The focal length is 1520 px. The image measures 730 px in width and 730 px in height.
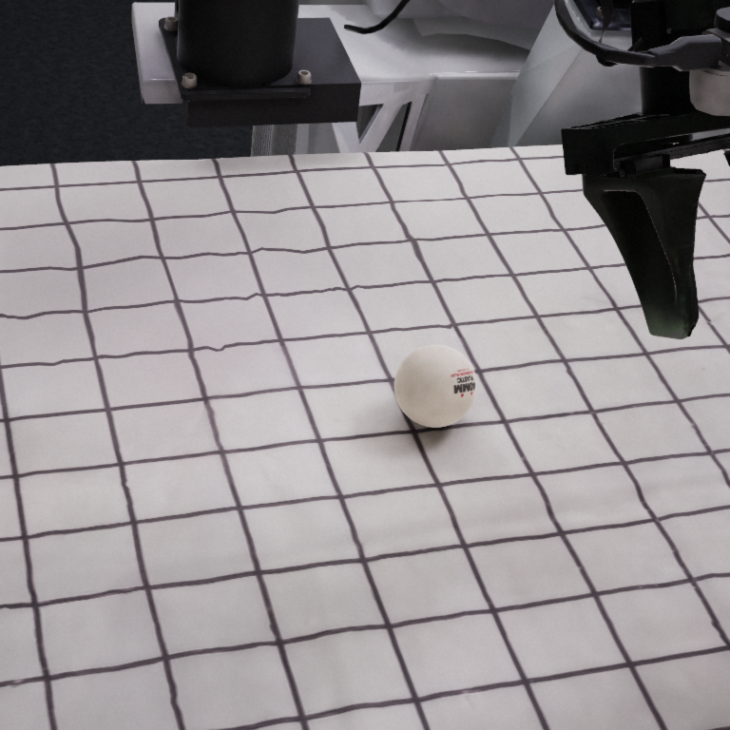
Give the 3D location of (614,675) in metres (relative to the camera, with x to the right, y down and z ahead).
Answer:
(0.104, 0.130, 0.636)

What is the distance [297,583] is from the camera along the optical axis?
65.7cm

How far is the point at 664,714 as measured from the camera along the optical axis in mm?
623

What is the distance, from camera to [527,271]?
0.859 m

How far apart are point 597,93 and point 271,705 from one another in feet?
2.069

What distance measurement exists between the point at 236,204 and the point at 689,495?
1.039 ft

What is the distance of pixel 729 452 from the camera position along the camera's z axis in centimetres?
75.3

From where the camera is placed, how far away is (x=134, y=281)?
81.2cm

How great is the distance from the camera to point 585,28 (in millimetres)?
1058

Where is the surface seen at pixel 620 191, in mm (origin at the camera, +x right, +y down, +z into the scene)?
(105, -71, 622)

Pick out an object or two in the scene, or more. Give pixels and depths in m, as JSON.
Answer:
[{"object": "white table tennis ball", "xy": [449, 394], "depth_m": 0.719}]

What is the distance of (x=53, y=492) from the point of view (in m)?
0.684

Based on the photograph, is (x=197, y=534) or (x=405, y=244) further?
(x=405, y=244)

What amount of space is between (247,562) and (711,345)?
302 mm

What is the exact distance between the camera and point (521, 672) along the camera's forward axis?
0.632 m

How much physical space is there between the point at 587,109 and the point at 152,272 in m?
0.427

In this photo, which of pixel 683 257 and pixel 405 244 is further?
pixel 405 244

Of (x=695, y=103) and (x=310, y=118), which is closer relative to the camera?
(x=695, y=103)
